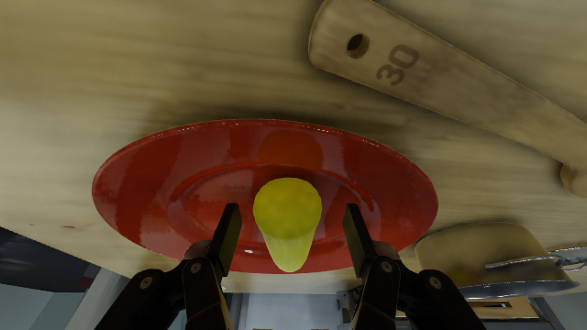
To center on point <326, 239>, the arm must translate right.
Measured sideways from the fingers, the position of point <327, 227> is 0.037 metres right.
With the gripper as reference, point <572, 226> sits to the right.
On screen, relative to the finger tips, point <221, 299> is lower.
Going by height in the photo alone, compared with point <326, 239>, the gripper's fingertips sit higher.
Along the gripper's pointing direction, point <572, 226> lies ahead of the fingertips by 0.038 metres.
